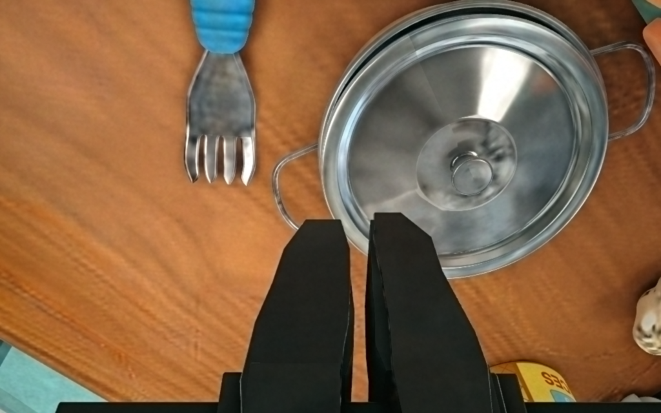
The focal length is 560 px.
Query: Need depth of the surface at (88, 259) from the camera.
Options: 17.6 in | 9.5 in
Result: 9.5 in
Query: Along the viewing direction, how far away is the surface at (314, 158)?
Options: 8.8 in | 6.0 in
Result: 8.8 in
Query: Which is closer: the surface at (328, 248), the surface at (547, 131)?
Options: the surface at (328, 248) | the surface at (547, 131)
Result: the surface at (328, 248)
